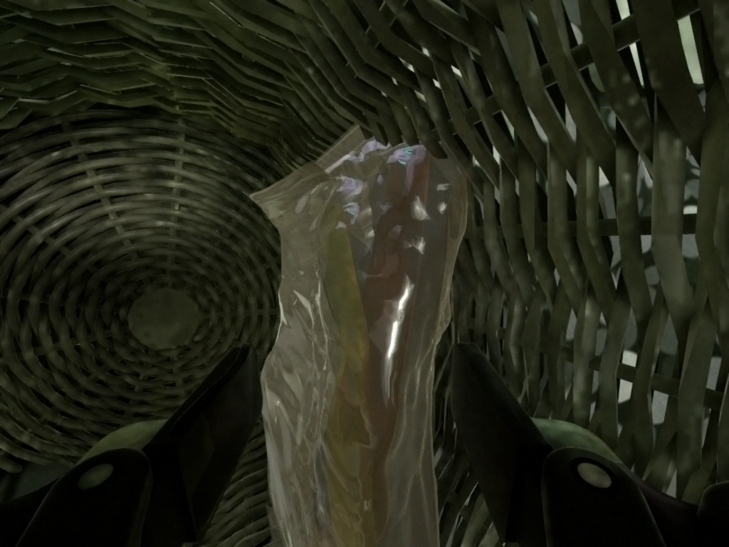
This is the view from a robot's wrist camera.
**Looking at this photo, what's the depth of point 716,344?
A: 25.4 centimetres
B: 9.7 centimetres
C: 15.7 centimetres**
A: 25.4 centimetres

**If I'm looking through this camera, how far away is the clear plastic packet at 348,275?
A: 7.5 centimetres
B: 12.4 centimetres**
A: 7.5 centimetres

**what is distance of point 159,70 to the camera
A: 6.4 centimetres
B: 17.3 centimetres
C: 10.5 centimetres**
C: 10.5 centimetres

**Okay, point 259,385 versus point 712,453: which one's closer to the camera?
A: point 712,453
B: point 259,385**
A: point 712,453

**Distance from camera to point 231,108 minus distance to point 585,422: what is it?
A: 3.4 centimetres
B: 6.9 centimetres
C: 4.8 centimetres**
C: 4.8 centimetres

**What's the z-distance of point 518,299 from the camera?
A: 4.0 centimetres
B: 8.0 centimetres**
B: 8.0 centimetres

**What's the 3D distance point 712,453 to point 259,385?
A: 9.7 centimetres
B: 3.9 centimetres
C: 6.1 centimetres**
A: 9.7 centimetres

